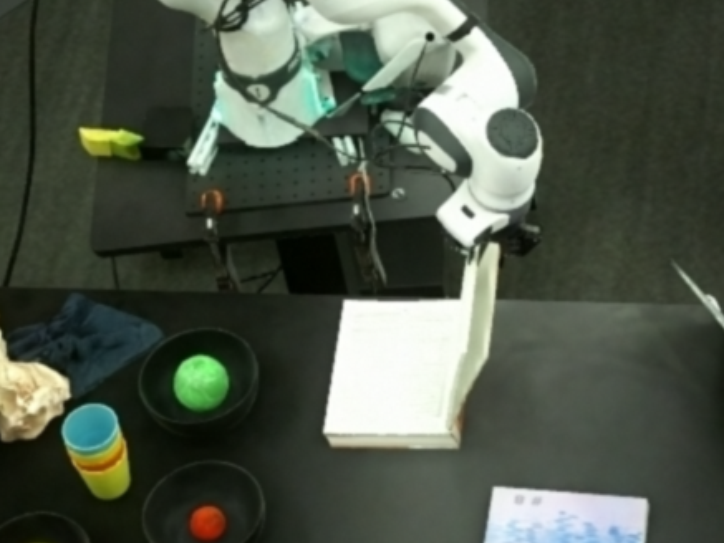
For the yellow cup near (110, 489) and pixel (57, 48), whose distance to the camera is larger?
pixel (57, 48)
Along the viewing direction, how far away is the book near (388, 355), in m? Roughly is fine. Leave out the unit.
4.0
Where along the depth axis is pixel (598, 413), counting from the camera, in m? Roughly is fine. Leave out the unit.
3.9
Depth to pixel (212, 441), please. I need it in m. Roughly is fine. Leave out the unit.
4.0
how far away is pixel (549, 386) from the camera in this shot
I need it in m. Roughly is fine. Leave out the unit.
4.0
what is distance of pixel (375, 363) to the camera
I need it in m. Roughly is fine. Leave out the unit.
4.0
